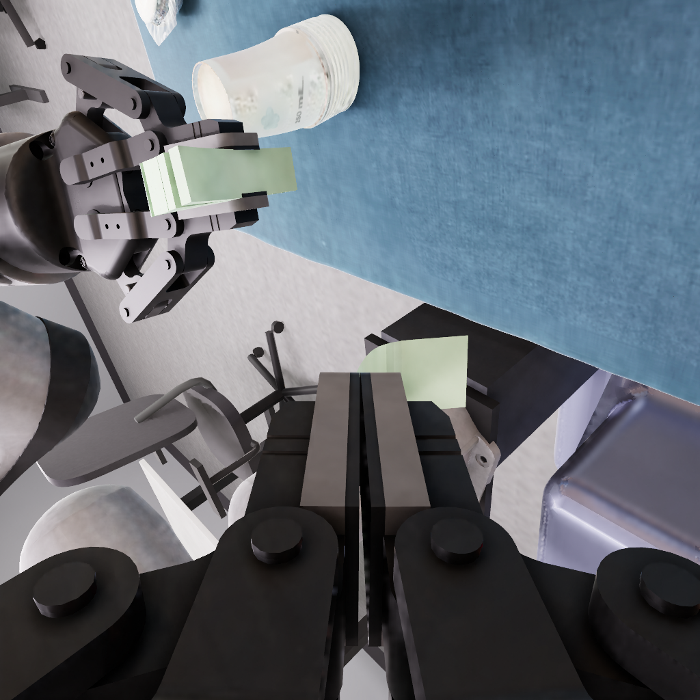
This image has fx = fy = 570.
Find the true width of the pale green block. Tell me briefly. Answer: Probably around 2.0 cm.
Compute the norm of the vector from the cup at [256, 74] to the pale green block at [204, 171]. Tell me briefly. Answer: ~23.2 cm
